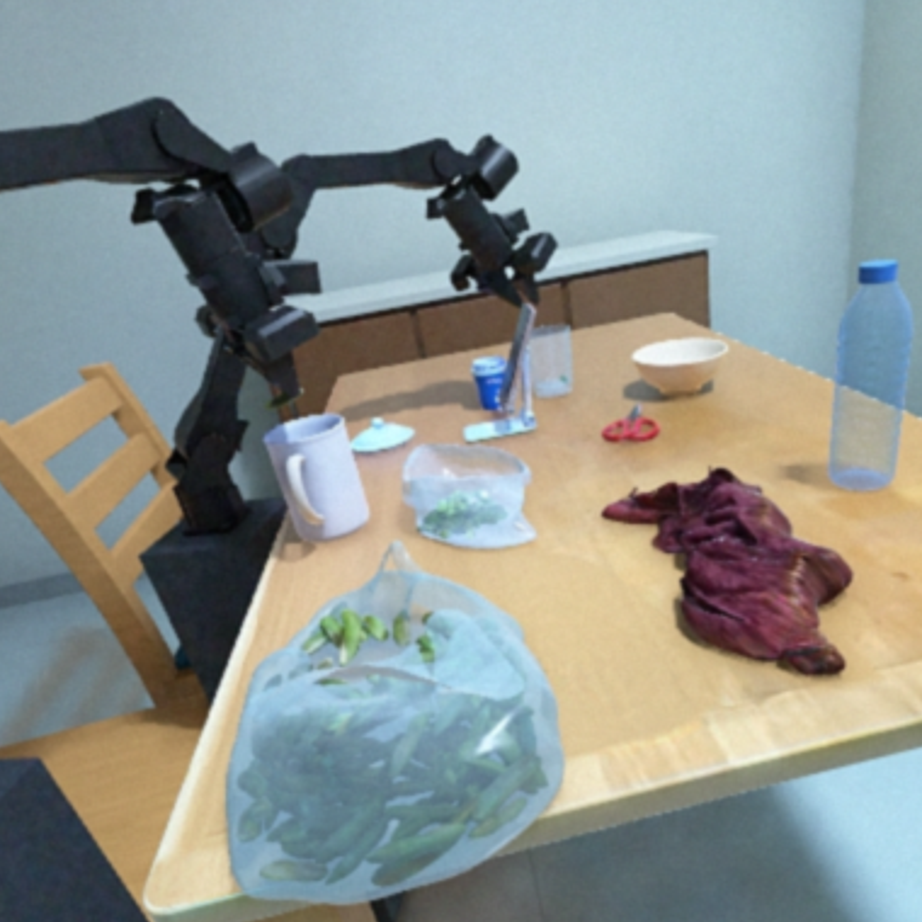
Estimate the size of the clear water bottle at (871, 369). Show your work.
Real span ≈ 19.6 cm
Endpoints: (862, 490), (879, 283)
Apparent span = √((879 - 862)² + (490 - 283)²) = 208 px
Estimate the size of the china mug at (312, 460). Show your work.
Real span ≈ 15.2 cm
Endpoints: (300, 417), (335, 540)
Apparent span = √((335 - 300)² + (540 - 417)²) = 128 px
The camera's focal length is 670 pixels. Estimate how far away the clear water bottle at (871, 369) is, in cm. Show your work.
Distance = focal length × real span / apparent span = 670 × 19.6 / 208 = 63.1 cm
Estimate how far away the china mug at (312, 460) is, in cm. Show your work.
Distance = focal length × real span / apparent span = 670 × 15.2 / 128 = 79.6 cm
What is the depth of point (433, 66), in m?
1.943
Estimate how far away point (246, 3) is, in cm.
180.7
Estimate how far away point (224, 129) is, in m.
1.917
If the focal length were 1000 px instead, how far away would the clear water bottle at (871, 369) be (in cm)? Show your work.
Distance = focal length × real span / apparent span = 1000 × 19.6 / 208 = 94.2 cm
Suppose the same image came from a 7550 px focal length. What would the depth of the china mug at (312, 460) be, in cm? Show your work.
Distance = focal length × real span / apparent span = 7550 × 15.2 / 128 = 896.6 cm
